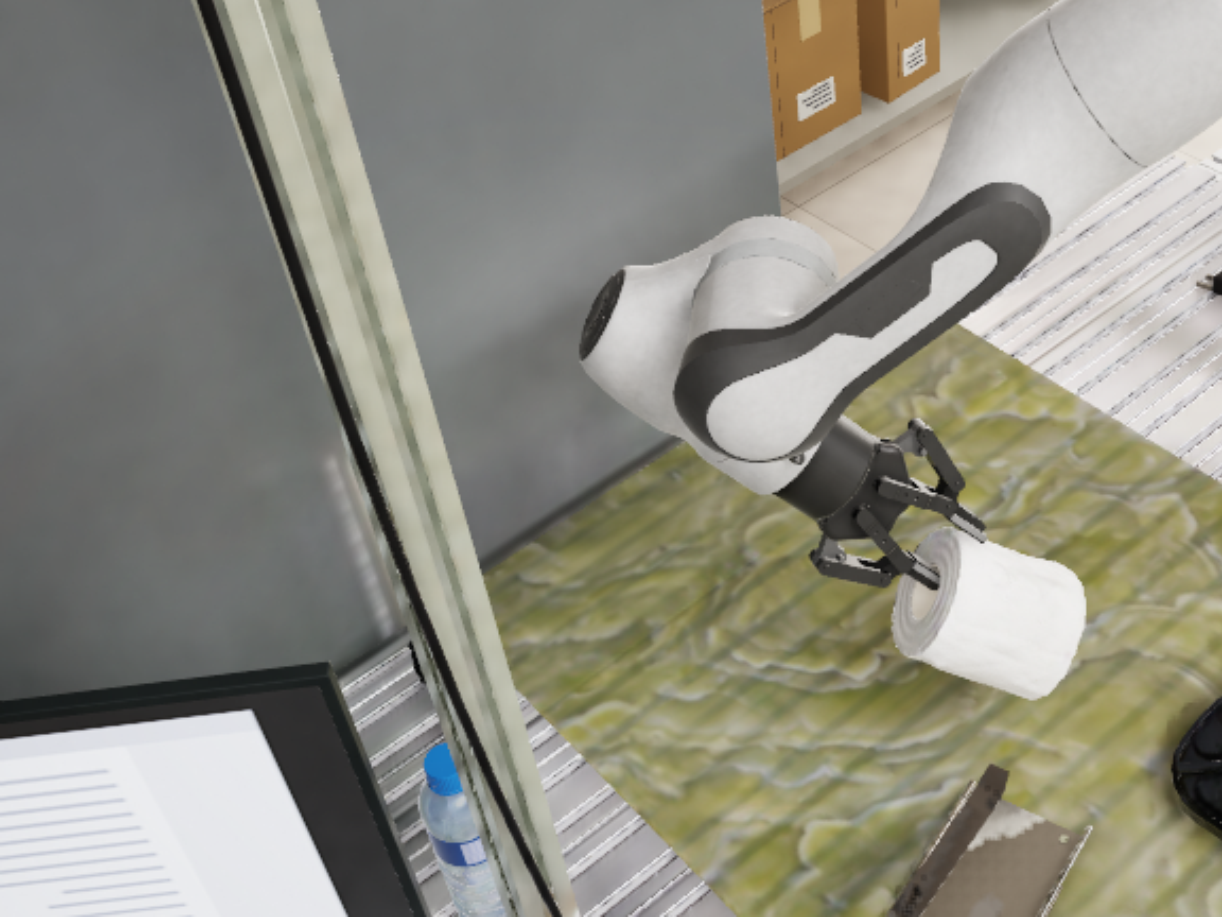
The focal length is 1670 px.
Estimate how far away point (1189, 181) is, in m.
1.83
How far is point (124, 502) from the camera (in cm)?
121.7
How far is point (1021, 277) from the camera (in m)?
1.75
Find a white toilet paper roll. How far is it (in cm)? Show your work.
Pixel: (1000, 618)
Edge pixels: (899, 582), (1077, 643)
Apparent span = sqrt((1077 - 899)^2 + (643 - 582)^2) = 188 px
True span: about 14.4 cm
Distance = focal length * true span / apparent span = 1670 * 14.4 / 188 = 127.9 cm
